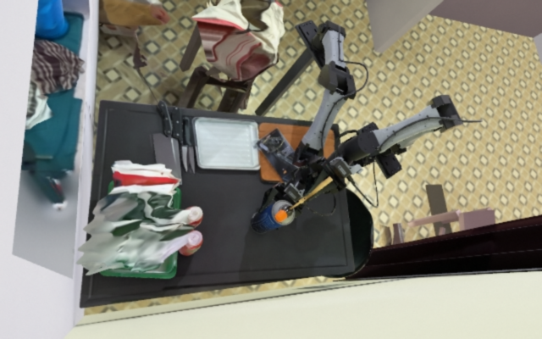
Guess how far the rectangular tray @ (x=212, y=148) is from the lens. Reply in plain English. From the lens, the rectangular tray @ (x=212, y=148) is about 1236mm away.
I'm checking: the crumpled packets @ (x=132, y=217) further than 600mm from the camera? Answer yes or no. yes
Does the spot at (x=41, y=62) appear closer to the camera than the striped cloth bag @ (x=253, y=43) in this picture? Answer yes or no. yes
